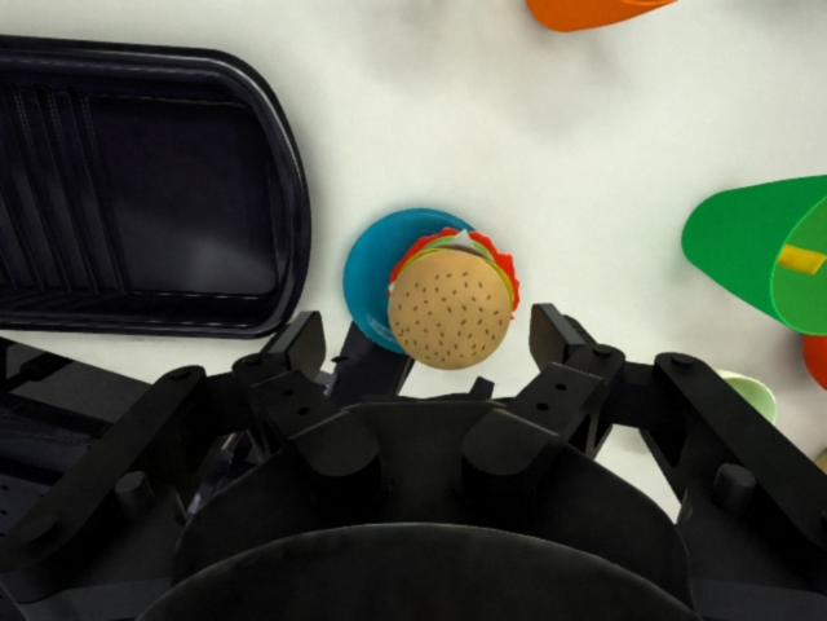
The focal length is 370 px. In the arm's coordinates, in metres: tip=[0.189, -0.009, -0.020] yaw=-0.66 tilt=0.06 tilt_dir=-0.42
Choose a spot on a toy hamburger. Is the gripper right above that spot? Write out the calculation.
Toy hamburger: pixel (468, 316)
Going straight down, the gripper lands at: (422, 299)
Error right in the picture ≈ 0.022 m
Error up in the picture ≈ -0.008 m
Picture right, in the arm's axes = (cos(yaw), sin(yaw)) = (cos(-0.66), sin(-0.66)) = (0.790, -0.613)
Picture up, in the arm's axes = (-sin(yaw), cos(yaw)) = (0.613, 0.790)
Move = error right × picture right + error up × picture up = 0.022 × (0.790, -0.613) + (-0.008) × (0.613, 0.790) = (0.012, -0.020) m
Target = tip + move = (0.189, -0.009) + (0.012, -0.020) = (0.201, -0.029) m
Distance to move = √(0.012² + (-0.020)²) = 0.023 m
Lined up (within 0.02 m)? 0.023 ≥ 0.02, so no
